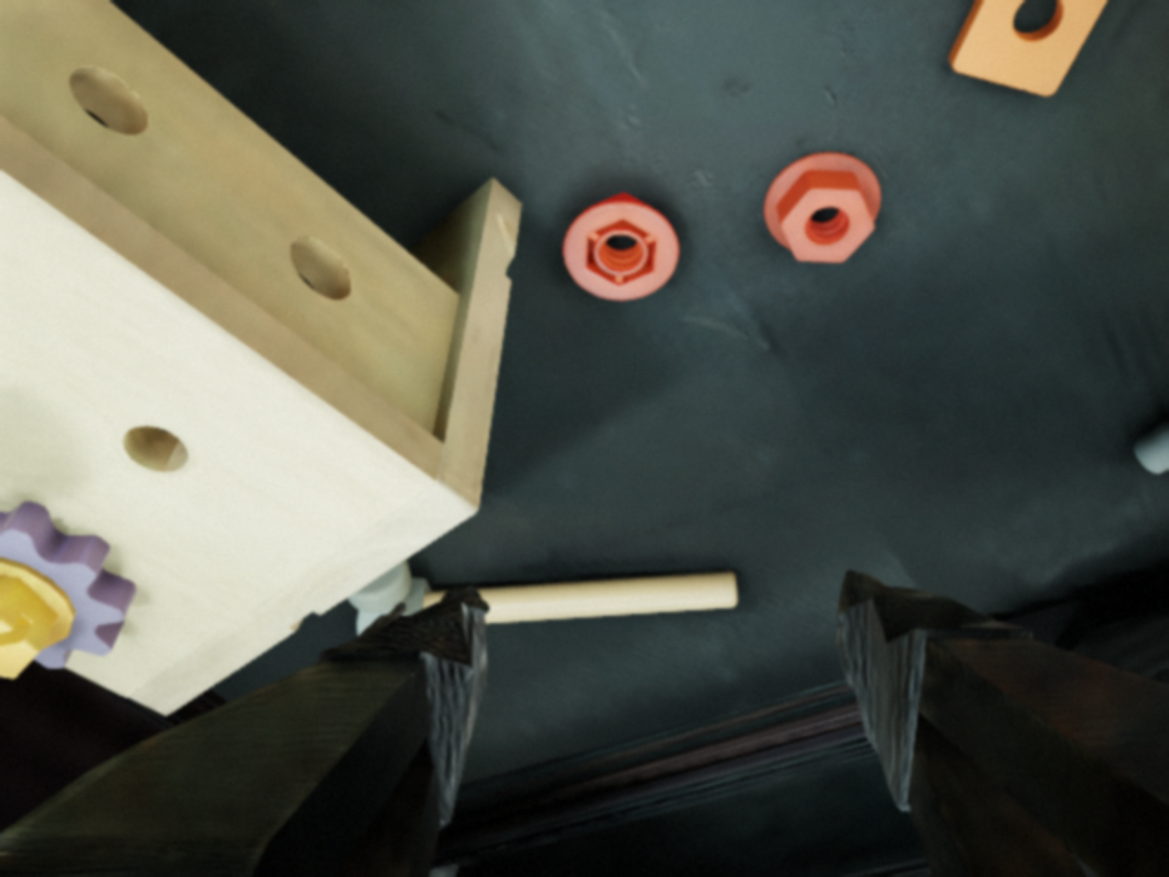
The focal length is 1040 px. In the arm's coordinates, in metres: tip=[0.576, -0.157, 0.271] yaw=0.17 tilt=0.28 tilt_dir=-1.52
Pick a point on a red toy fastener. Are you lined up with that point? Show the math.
Red toy fastener: pixel (813, 174)
Spot straight below the gripper: (647, 52)
Error right in the image: about 0.048 m
Error up in the image: about -0.034 m
Image right, in the arm's axes = (cos(yaw), sin(yaw)) = (cos(0.17), sin(0.17)) = (0.986, 0.169)
Image up, in the arm's axes = (-sin(yaw), cos(yaw)) = (-0.169, 0.986)
Move = error right * image right + error up * image up = 0.048 * (0.986, 0.169) + (-0.034) * (-0.169, 0.986) = (0.053, -0.025) m
New position = tip + move = (0.576, -0.157) + (0.053, -0.025) = (0.629, -0.182) m
Distance to move = sqrt(0.053^2 + (-0.025)^2) = 0.059 m
Lined up (within 0.02 m)? 0.059 >= 0.02, so no
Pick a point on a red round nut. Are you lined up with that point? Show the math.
Red round nut: pixel (645, 258)
Spot straight below the gripper: (647, 52)
Error right in the image: about 0.000 m
Error up in the image: about -0.058 m
Image right, in the arm's axes = (cos(yaw), sin(yaw)) = (cos(0.17), sin(0.17)) = (0.986, 0.169)
Image up, in the arm's axes = (-sin(yaw), cos(yaw)) = (-0.169, 0.986)
Move = error right * image right + error up * image up = 0.000 * (0.986, 0.169) + (-0.058) * (-0.169, 0.986) = (0.010, -0.057) m
New position = tip + move = (0.576, -0.157) + (0.010, -0.057) = (0.586, -0.214) m
Distance to move = sqrt(0.010^2 + (-0.057)^2) = 0.058 m
Lined up (within 0.02 m)? 0.058 >= 0.02, so no
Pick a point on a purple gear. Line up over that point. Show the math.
Purple gear: pixel (86, 587)
Spot straight below the gripper: (647, 52)
Error right in the image: about -0.126 m
Error up in the image: about -0.065 m
Image right, in the arm's axes = (cos(yaw), sin(yaw)) = (cos(0.17), sin(0.17)) = (0.986, 0.169)
Image up, in the arm's axes = (-sin(yaw), cos(yaw)) = (-0.169, 0.986)
Move = error right * image right + error up * image up = -0.126 * (0.986, 0.169) + (-0.065) * (-0.169, 0.986) = (-0.113, -0.085) m
New position = tip + move = (0.576, -0.157) + (-0.113, -0.085) = (0.463, -0.242) m
Distance to move = sqrt((-0.113)^2 + (-0.085)^2) = 0.141 m
Lined up already (within 0.02 m)? 0.141 >= 0.02, so no
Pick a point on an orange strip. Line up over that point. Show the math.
Orange strip: pixel (1027, 68)
Spot straight below the gripper: (647, 52)
Error right in the image: about 0.101 m
Error up in the image: about -0.003 m
Image right, in the arm's axes = (cos(yaw), sin(yaw)) = (cos(0.17), sin(0.17)) = (0.986, 0.169)
Image up, in the arm's axes = (-sin(yaw), cos(yaw)) = (-0.169, 0.986)
Move = error right * image right + error up * image up = 0.101 * (0.986, 0.169) + (-0.003) * (-0.169, 0.986) = (0.100, 0.014) m
New position = tip + move = (0.576, -0.157) + (0.100, 0.014) = (0.676, -0.143) m
Distance to move = sqrt(0.100^2 + 0.014^2) = 0.101 m
Lined up already (within 0.02 m)? 0.101 >= 0.02, so no
